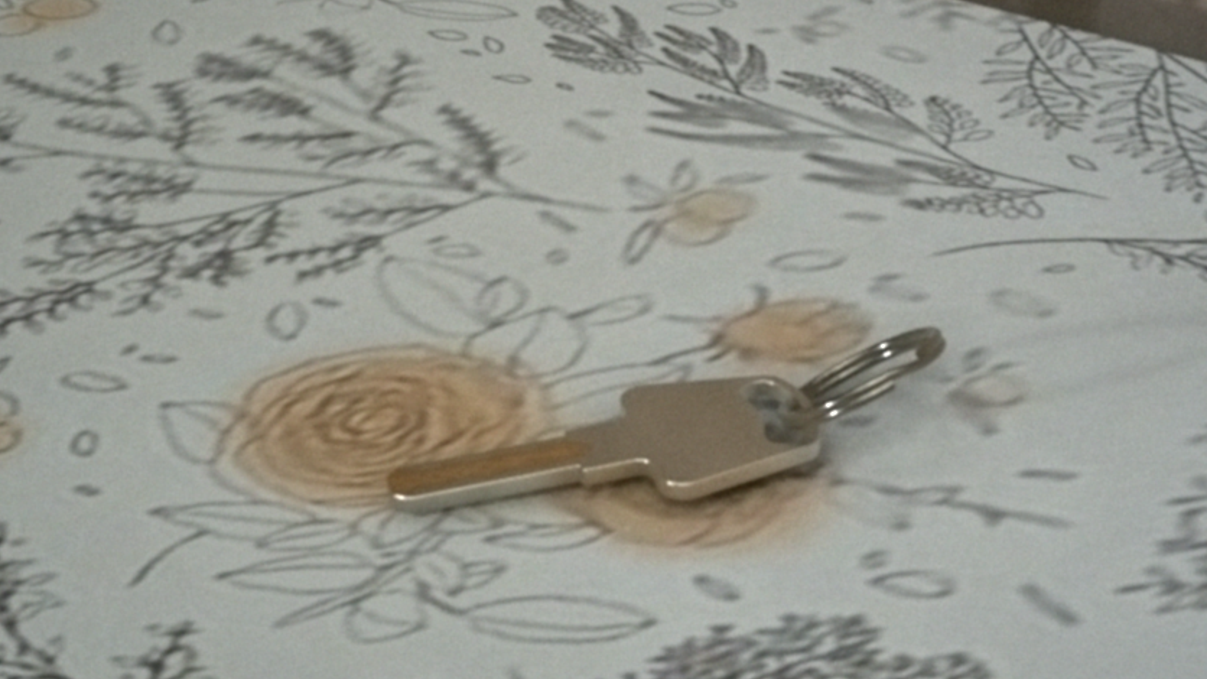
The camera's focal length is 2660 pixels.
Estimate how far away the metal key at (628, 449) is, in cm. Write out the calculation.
Real size ≈ 5.9 cm
Edges: (390, 498), (879, 398)
Size in pixels = √((879 - 390)² + (498 - 398)²) = 499 px
Depth = focal length · real size / size in pixels = 2660 · 5.9 / 499 = 31.5 cm
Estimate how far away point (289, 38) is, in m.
0.446
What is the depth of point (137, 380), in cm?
34.8
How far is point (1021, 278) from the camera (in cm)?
36.3
